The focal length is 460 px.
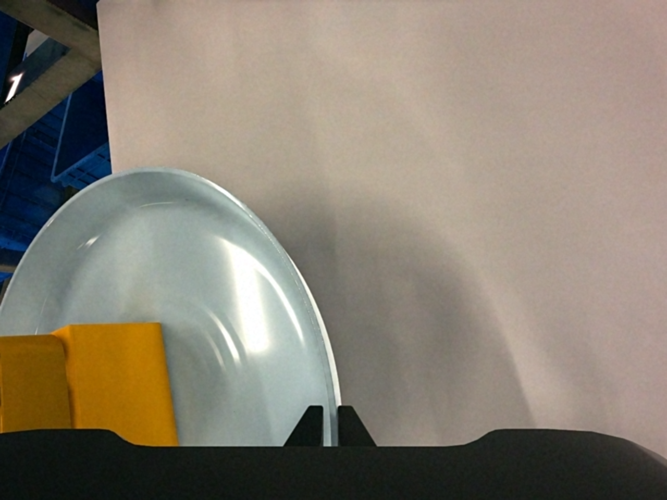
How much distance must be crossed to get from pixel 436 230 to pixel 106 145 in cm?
83.1

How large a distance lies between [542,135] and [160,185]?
14.2 centimetres

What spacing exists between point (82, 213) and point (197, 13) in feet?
0.438

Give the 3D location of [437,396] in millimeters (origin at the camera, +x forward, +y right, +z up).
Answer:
(162, 37, -52)

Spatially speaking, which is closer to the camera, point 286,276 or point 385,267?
point 286,276

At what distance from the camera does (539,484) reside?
0.019 metres

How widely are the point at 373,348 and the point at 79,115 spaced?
108.1cm

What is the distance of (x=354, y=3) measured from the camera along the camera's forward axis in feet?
0.662

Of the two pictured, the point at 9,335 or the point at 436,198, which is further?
the point at 9,335

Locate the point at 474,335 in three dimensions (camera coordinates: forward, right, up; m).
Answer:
(0.158, 0.049, -0.030)

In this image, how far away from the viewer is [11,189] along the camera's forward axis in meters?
1.128

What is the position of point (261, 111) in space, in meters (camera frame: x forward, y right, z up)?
(0.221, -0.035, 0.067)

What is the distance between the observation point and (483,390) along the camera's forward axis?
0.154 metres

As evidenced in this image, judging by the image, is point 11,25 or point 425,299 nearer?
point 425,299

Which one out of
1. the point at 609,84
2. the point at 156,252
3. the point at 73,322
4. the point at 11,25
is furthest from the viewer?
the point at 11,25

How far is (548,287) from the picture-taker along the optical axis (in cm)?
14.8

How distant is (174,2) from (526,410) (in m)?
0.277

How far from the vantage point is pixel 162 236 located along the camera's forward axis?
0.190 m

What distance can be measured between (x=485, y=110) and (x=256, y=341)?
0.118 m

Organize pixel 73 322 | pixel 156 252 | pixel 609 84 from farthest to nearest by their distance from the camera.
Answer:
pixel 73 322 > pixel 156 252 > pixel 609 84

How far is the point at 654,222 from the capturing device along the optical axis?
0.447ft

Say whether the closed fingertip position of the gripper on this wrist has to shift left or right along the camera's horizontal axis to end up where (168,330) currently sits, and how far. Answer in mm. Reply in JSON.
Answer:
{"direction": "left", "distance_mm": 64}

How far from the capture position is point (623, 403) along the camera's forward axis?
13.4 centimetres

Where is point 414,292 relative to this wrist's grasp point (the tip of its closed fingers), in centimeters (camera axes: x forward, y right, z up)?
(4.1, 3.2, 3.2)

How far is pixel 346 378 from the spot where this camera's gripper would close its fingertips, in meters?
0.051

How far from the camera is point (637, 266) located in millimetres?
137

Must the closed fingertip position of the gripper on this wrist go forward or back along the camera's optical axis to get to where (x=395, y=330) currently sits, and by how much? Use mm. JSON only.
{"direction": "forward", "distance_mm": 43}
